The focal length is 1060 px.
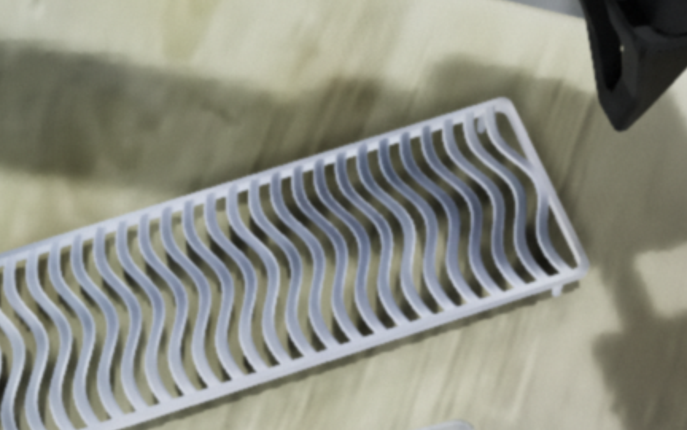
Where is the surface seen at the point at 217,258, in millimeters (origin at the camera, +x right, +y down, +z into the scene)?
(-50, 17, 419)

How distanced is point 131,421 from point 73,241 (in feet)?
0.262

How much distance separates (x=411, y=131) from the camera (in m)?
0.440

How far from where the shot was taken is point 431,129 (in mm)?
445

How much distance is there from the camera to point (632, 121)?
0.328 meters

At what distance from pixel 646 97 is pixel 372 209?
0.145 metres

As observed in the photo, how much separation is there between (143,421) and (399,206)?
130 millimetres

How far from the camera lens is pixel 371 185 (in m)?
0.430

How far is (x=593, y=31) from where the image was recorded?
32.2 centimetres

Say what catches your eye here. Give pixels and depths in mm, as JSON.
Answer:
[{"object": "white wavy tray", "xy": [337, 156], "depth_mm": 437}]

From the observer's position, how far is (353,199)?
42.7 cm

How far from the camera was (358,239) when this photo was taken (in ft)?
1.375

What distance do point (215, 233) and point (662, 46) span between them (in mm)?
213

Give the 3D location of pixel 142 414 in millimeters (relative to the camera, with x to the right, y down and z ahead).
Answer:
(-75, 74, 392)

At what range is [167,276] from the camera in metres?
0.417

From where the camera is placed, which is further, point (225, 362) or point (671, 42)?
point (225, 362)

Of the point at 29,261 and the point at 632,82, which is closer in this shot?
the point at 632,82
